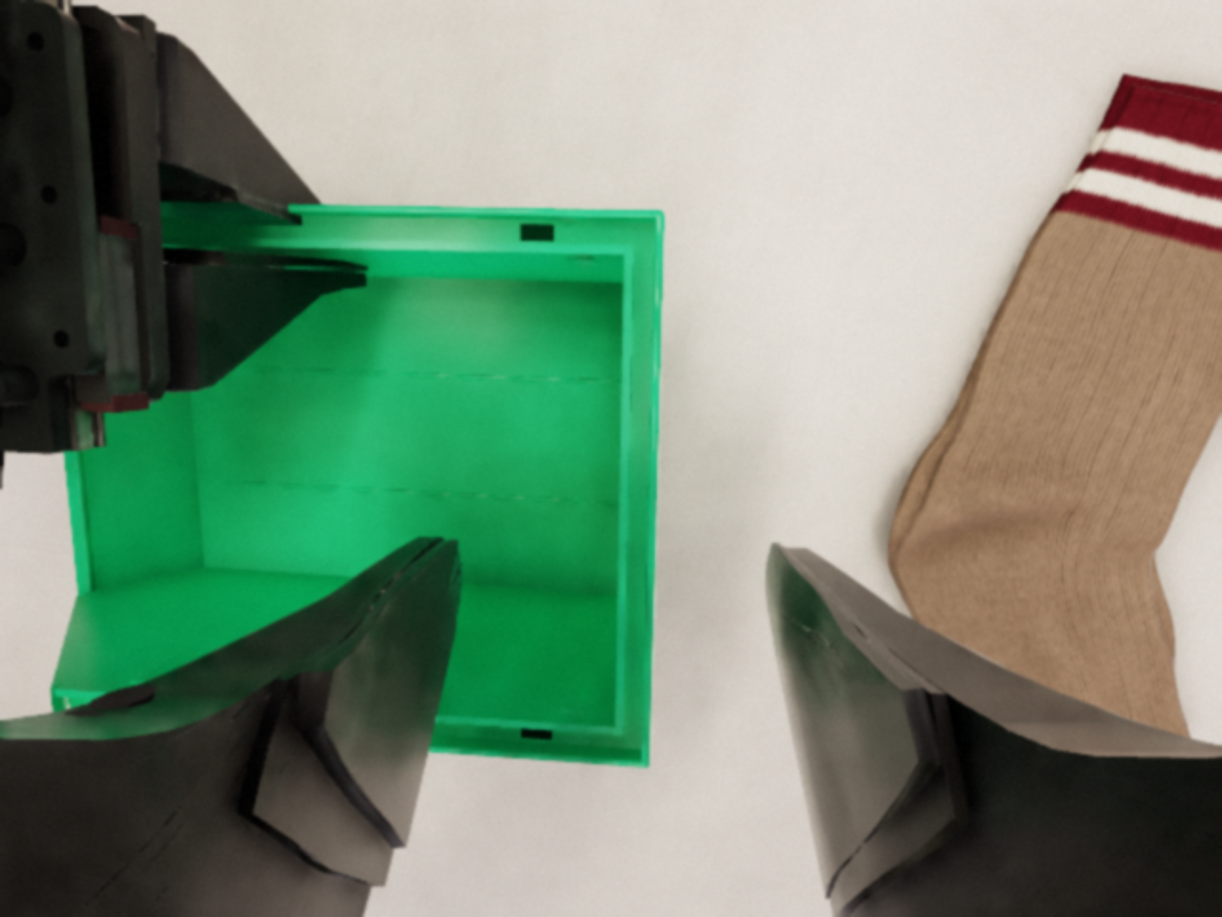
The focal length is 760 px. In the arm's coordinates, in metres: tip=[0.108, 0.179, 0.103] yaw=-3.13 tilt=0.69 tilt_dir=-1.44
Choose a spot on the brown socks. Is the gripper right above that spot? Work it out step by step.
Brown socks: pixel (915, 495)
Where the gripper would land: (631, 511)
Offset right in the image ≈ 0.092 m
Offset up in the image ≈ -0.021 m (measured parallel to the ground, though from here the point appears above the landing spot)
Image right, in the arm's axes = (cos(yaw), sin(yaw)) = (cos(-3.13), sin(-3.13)) = (-1.000, -0.012)
Image up, in the arm's axes = (-sin(yaw), cos(yaw)) = (0.012, -1.000)
Move = offset right × image right + offset up × image up = 0.092 × (-1.000, -0.012) + (-0.021) × (0.012, -1.000) = (-0.092, 0.020) m
Goal = tip + move = (0.108, 0.179) + (-0.092, 0.020) = (0.016, 0.199) m
Distance to move = √((-0.092)² + 0.020²) = 0.094 m
Lined up (within 0.02 m)? 0.094 ≥ 0.02, so no
